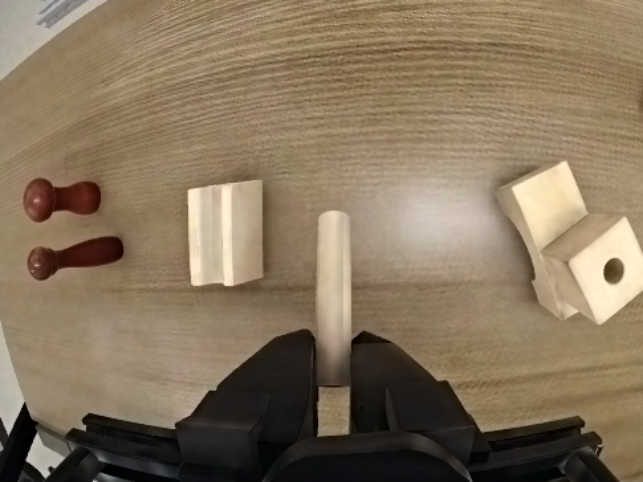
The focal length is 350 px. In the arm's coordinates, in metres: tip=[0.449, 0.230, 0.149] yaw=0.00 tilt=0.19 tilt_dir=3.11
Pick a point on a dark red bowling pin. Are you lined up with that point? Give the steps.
Dark red bowling pin: pixel (97, 250)
Where the gripper would land: (368, 291)
Gap right in the image: about -0.161 m
Gap up in the image: about 0.022 m
Image right, in the arm's axes = (cos(yaw), sin(yaw)) = (cos(0.00), sin(0.00)) = (1.000, 0.000)
Image up, in the arm's axes = (-sin(yaw), cos(yaw)) = (0.000, 1.000)
Move = gap right * image right + gap up * image up = -0.161 * (1.000, 0.000) + 0.022 * (0.000, 1.000) = (-0.161, 0.022) m
Goal = tip + move = (0.449, 0.230) + (-0.161, 0.022) = (0.288, 0.252) m
Length of the move = sqrt((-0.161)^2 + 0.022^2) = 0.162 m
Lined up (within 0.02 m)? 0.162 >= 0.02, so no
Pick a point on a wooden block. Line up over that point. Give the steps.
Wooden block: pixel (560, 208)
Where the gripper would land: (368, 291)
Gap right in the image: about 0.084 m
Gap up in the image: about 0.046 m
Image right, in the arm's axes = (cos(yaw), sin(yaw)) = (cos(0.00), sin(0.00)) = (1.000, 0.000)
Image up, in the arm's axes = (-sin(yaw), cos(yaw)) = (0.000, 1.000)
Move = gap right * image right + gap up * image up = 0.084 * (1.000, 0.000) + 0.046 * (0.000, 1.000) = (0.084, 0.046) m
Goal = tip + move = (0.449, 0.230) + (0.084, 0.046) = (0.533, 0.276) m
Length of the move = sqrt(0.084^2 + 0.046^2) = 0.096 m
Lined up already (within 0.02 m)? 0.096 >= 0.02, so no
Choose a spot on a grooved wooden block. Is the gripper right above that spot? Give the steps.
Grooved wooden block: pixel (227, 224)
Where the gripper would land: (368, 291)
Gap right in the image: about -0.059 m
Gap up in the image: about 0.036 m
Image right, in the arm's axes = (cos(yaw), sin(yaw)) = (cos(0.00), sin(0.00)) = (1.000, 0.000)
Image up, in the arm's axes = (-sin(yaw), cos(yaw)) = (0.000, 1.000)
Move = gap right * image right + gap up * image up = -0.059 * (1.000, 0.000) + 0.036 * (0.000, 1.000) = (-0.059, 0.036) m
Goal = tip + move = (0.449, 0.230) + (-0.059, 0.036) = (0.390, 0.266) m
Length of the move = sqrt((-0.059)^2 + 0.036^2) = 0.069 m
Lined up (within 0.02 m)? 0.069 >= 0.02, so no
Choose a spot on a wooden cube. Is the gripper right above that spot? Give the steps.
Wooden cube: pixel (591, 265)
Where the gripper would land: (368, 291)
Gap right in the image: about 0.085 m
Gap up in the image: about 0.027 m
Image right, in the arm's axes = (cos(yaw), sin(yaw)) = (cos(0.00), sin(0.00)) = (1.000, 0.000)
Image up, in the arm's axes = (-sin(yaw), cos(yaw)) = (0.000, 1.000)
Move = gap right * image right + gap up * image up = 0.085 * (1.000, 0.000) + 0.027 * (0.000, 1.000) = (0.085, 0.027) m
Goal = tip + move = (0.449, 0.230) + (0.085, 0.027) = (0.534, 0.257) m
Length of the move = sqrt(0.085^2 + 0.027^2) = 0.089 m
Lined up (within 0.02 m)? 0.089 >= 0.02, so no
